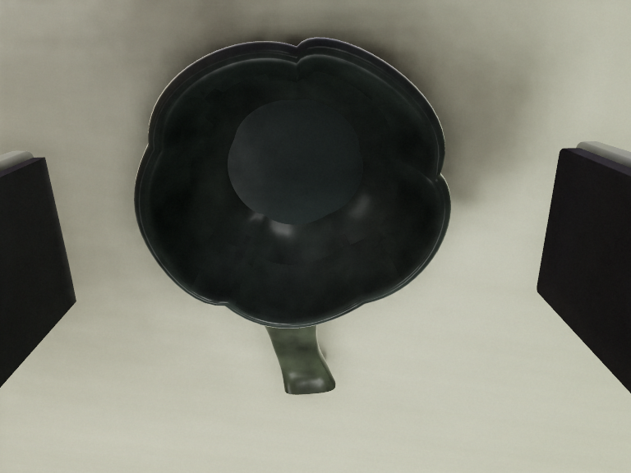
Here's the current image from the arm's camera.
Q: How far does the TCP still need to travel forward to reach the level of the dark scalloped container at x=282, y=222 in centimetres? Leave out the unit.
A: 3.5
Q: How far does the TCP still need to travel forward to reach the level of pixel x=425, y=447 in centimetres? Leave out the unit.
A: 6.4
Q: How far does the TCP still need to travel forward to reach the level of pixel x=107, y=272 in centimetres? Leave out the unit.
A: 4.4
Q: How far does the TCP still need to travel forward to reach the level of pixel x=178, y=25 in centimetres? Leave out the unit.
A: 3.0
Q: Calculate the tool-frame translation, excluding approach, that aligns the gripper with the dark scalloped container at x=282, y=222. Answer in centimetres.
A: 0.7 left and 1.2 down
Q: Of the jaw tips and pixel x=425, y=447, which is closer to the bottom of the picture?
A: Pixel x=425, y=447.
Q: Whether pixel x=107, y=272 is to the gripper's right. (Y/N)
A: N.
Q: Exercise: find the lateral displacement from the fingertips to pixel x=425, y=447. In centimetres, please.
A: 4.5 right
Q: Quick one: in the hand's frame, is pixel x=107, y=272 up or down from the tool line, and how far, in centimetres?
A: 3.0 down
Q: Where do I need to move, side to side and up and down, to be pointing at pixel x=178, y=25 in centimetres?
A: 2.7 left and 3.5 up
